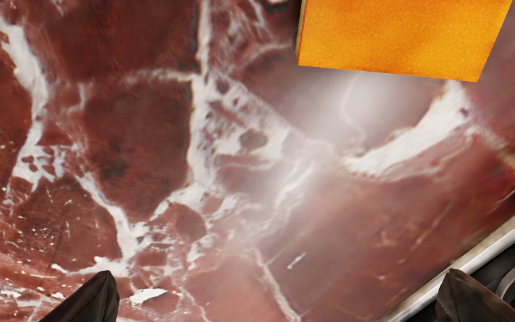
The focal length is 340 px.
Q1. How much does the wrist need to advance for the fingertips to be even with the point at (489, 62)? Give it in inches. Reply in plain English.
A1. 3.4 inches ahead.

Q2. how much further forward from fingertips to the point at (26, 135)
Give it in inches. Reply in plain English.
A2. Approx. 3.3 inches.

Q3. Give the horizontal offset in the image from the fingertips to the point at (489, 62). Give it in inches. Reply in plain English.
A3. Estimate: 3.7 inches to the right.

